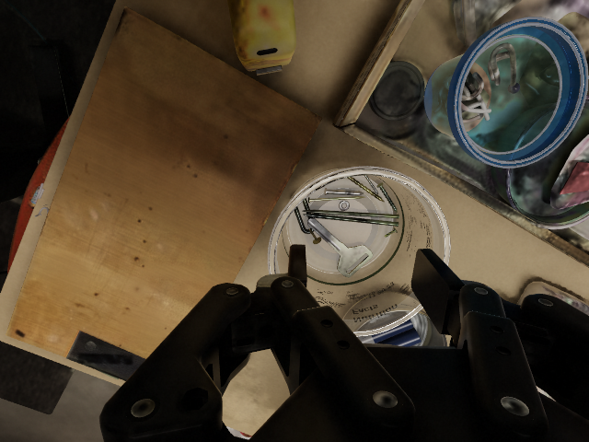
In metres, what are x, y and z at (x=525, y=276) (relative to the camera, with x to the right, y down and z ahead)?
(0.206, 0.050, 0.310)

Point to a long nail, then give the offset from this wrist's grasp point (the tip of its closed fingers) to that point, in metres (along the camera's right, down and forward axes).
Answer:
(369,220), offset (0.029, -0.020, 0.106)

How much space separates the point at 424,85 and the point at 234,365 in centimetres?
22.1

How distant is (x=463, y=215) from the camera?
288 millimetres

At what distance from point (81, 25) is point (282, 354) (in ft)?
4.08

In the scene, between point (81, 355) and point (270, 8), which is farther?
point (81, 355)

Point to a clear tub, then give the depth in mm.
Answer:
[374,308], 254 mm

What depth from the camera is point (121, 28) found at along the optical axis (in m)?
0.21

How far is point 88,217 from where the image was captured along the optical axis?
0.25m

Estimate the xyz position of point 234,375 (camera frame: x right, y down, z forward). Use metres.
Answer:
(-0.020, 0.050, 0.114)

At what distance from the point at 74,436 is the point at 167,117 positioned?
1.82m

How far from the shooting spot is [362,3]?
9.18 inches

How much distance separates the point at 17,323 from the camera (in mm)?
271

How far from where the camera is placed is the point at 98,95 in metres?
0.22

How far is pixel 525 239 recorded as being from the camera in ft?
0.98

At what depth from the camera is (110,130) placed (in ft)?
0.76

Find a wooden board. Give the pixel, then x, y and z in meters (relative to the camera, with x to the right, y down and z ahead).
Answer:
[194, 169], at (-0.069, -0.035, 0.241)

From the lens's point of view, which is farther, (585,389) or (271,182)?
(271,182)

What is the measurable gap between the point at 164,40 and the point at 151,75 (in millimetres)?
23

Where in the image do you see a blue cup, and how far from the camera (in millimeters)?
[530, 69], 212 millimeters

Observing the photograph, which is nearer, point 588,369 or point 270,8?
point 588,369
